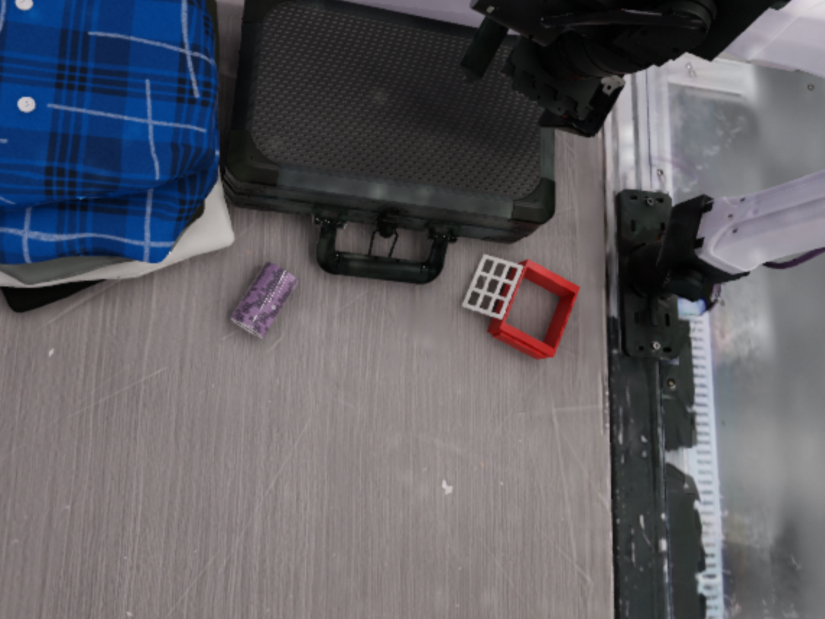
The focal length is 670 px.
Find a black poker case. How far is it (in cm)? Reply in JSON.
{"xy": [333, 154], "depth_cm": 64.7}
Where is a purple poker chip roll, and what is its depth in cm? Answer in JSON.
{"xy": [268, 302], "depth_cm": 65.8}
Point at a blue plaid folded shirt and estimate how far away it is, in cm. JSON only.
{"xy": [130, 52], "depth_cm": 54.6}
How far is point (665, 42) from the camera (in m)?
0.378
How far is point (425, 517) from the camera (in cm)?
69.2
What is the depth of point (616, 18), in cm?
37.3
